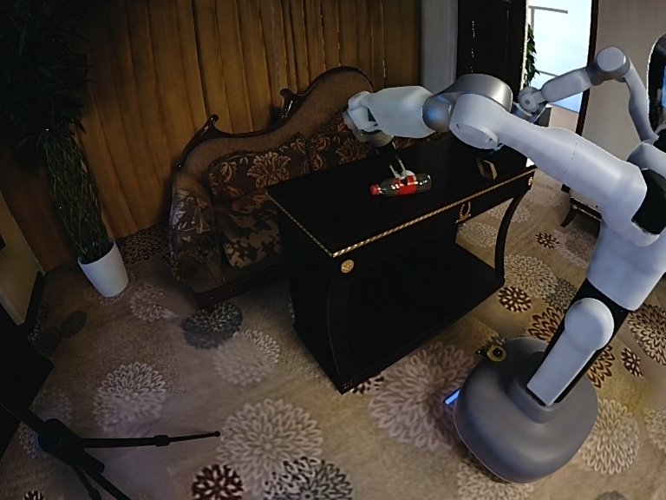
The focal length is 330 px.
Of the two, the clear plastic bottle at (395, 189) and the surface at (92, 386), which is closest to the camera? -> clear plastic bottle at (395, 189)
Of the two, the surface at (238, 204) and the surface at (64, 470), which is closest to the camera? -> surface at (64, 470)
Of the two, the surface at (256, 481) and the surface at (237, 384), which is closest to the camera? -> surface at (256, 481)
Of the two, the surface at (447, 121) and the surface at (469, 385), which is closest to the camera? -> surface at (447, 121)
